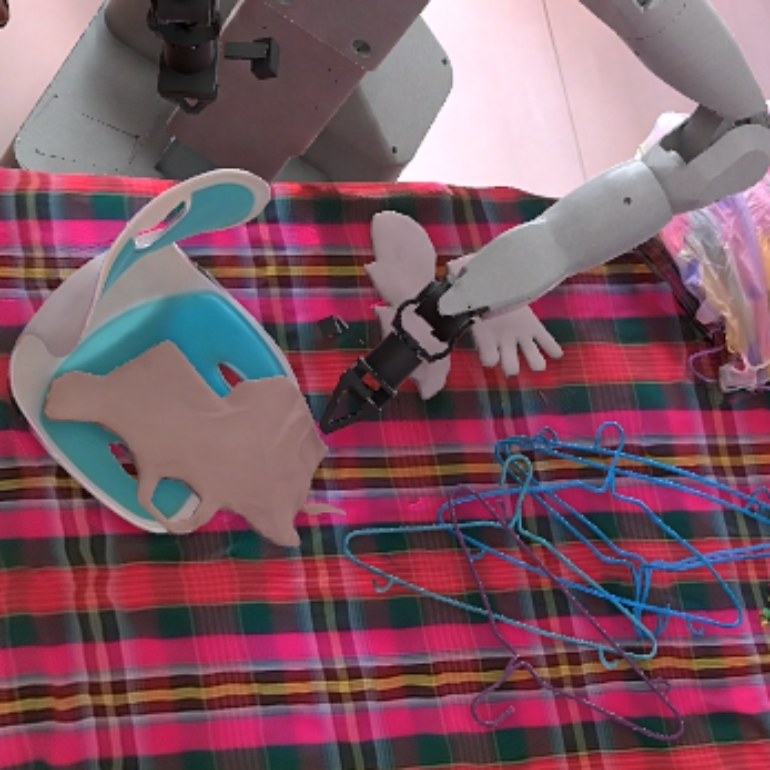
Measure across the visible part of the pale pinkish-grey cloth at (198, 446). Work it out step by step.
Physical span: about 36.1 cm
Endpoints: (44, 400), (310, 480)
Apparent span = sqrt((310 - 44)^2 + (480 - 400)^2) = 278 px
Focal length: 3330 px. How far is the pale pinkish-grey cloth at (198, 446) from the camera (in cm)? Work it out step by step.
Depth = focal length * physical span / apparent span = 3330 * 36.1 / 278 = 432.4 cm
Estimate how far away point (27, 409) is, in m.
4.145
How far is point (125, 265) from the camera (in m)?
4.013
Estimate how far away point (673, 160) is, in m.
4.288
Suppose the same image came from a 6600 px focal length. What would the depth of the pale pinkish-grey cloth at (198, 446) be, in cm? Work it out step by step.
Depth = focal length * physical span / apparent span = 6600 * 36.1 / 278 = 857.1 cm
